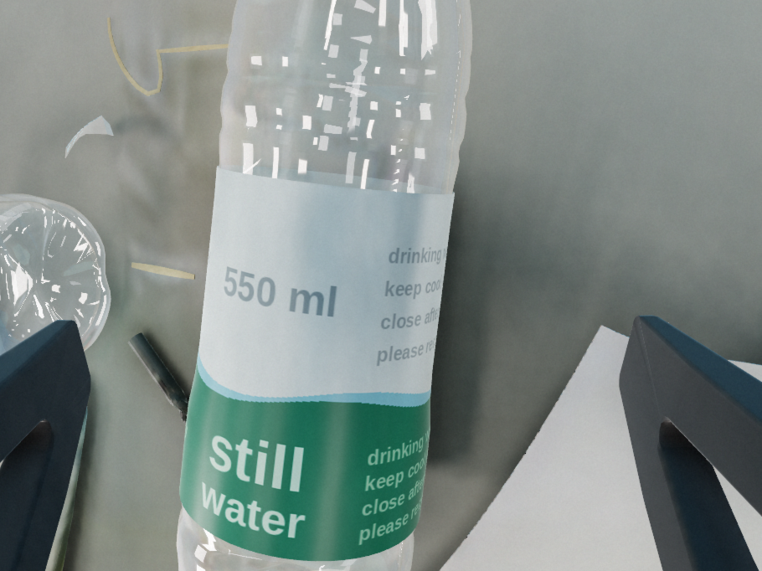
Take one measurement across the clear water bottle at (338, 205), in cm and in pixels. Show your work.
Actual size ≈ 5.7 cm
Opposite edges: (215, 192), (451, 217)
Size in the image = √((451 - 215)² + (217 - 192)²) = 237 px
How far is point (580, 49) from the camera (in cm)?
19.8
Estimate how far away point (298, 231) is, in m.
0.162
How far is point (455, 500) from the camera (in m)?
0.213
